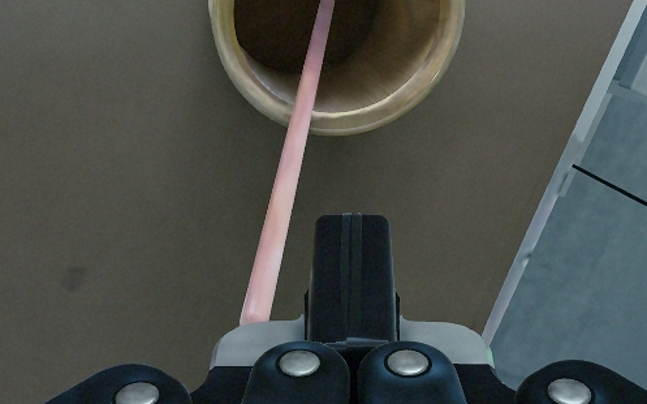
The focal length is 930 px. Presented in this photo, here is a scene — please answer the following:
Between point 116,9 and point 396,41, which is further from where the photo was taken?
point 116,9

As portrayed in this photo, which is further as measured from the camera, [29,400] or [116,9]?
[29,400]

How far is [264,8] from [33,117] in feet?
0.381

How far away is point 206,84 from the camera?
43.2cm

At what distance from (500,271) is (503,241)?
0.016m

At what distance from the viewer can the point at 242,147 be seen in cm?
44.1

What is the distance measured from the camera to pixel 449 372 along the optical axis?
0.109 m

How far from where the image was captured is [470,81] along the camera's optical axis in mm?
448

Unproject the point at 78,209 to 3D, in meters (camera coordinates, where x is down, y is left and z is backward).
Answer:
(0.003, 0.114, -0.438)

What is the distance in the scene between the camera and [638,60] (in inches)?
22.66

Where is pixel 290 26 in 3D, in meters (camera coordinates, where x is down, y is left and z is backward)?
(-0.077, 0.014, -0.413)

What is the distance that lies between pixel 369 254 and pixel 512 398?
1.33 inches

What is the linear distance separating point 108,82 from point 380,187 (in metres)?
0.137

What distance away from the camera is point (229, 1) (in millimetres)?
301

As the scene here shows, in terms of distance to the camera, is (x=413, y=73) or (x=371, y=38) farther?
(x=371, y=38)

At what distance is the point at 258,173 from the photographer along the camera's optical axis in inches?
17.54

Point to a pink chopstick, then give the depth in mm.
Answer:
(267, 248), 252 mm

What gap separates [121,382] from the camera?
108mm
